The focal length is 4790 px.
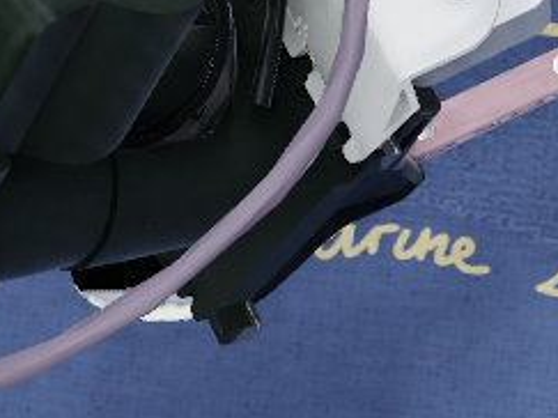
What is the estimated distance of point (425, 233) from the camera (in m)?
1.432

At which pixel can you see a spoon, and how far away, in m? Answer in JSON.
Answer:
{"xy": [474, 104], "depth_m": 1.355}

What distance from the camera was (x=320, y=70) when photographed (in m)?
1.231

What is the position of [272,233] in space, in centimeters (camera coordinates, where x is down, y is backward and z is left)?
(0.6, -125.6, 0.2)

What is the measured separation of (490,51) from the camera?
1.210 metres

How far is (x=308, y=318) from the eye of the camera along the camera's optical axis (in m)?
1.426

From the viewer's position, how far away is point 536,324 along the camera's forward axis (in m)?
1.420

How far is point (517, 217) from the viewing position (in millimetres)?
1431

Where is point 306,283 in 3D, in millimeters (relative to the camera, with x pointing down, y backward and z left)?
(22, -1429, -8)

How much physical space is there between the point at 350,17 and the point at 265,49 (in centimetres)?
11.9

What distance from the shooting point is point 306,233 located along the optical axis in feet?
4.124

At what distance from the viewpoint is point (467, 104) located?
1355 mm
